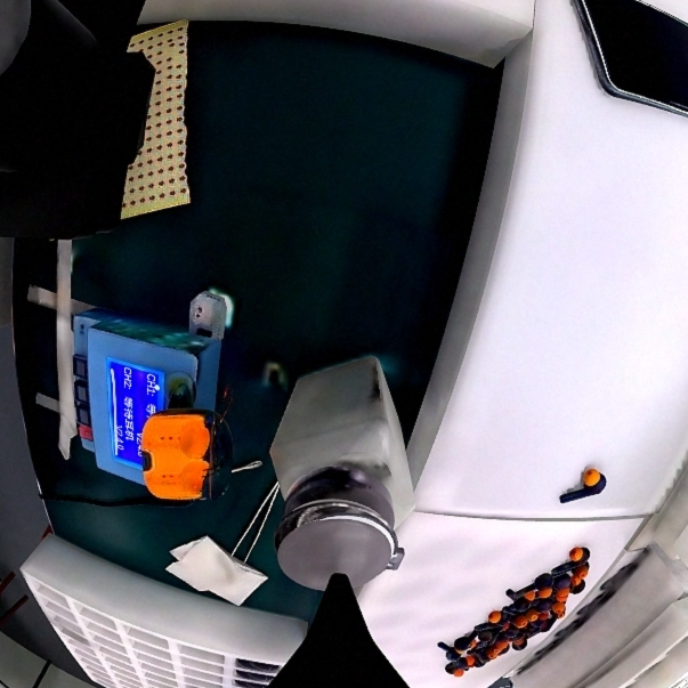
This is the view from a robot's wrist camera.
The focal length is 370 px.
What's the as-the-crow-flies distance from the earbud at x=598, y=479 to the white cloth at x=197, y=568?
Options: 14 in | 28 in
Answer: 14 in
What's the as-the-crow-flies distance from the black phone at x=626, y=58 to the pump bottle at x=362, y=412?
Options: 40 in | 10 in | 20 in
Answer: 10 in
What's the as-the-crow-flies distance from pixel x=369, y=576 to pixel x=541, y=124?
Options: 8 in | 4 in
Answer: 8 in
